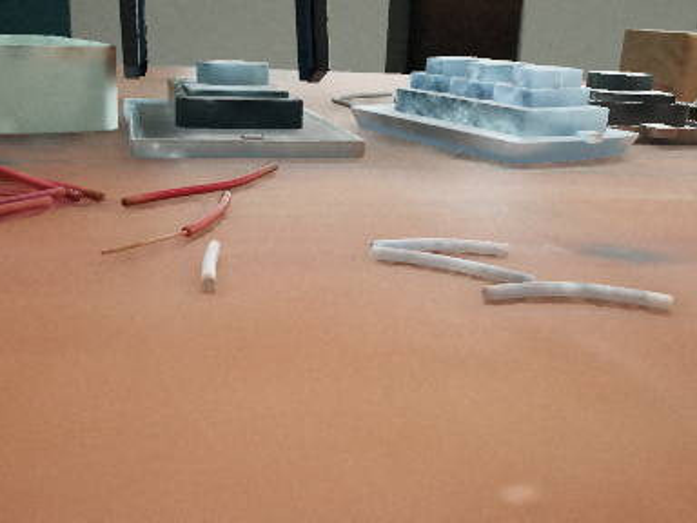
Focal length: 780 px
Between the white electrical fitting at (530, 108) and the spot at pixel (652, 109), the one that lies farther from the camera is the spot at pixel (652, 109).
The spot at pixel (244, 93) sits 29.8 cm from the camera.
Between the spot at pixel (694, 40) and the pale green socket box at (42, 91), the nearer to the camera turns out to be the pale green socket box at (42, 91).
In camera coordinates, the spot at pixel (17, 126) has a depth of 29.8 cm.
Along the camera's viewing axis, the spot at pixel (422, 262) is 16.6 cm out.
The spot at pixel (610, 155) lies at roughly 31.7 cm from the camera.
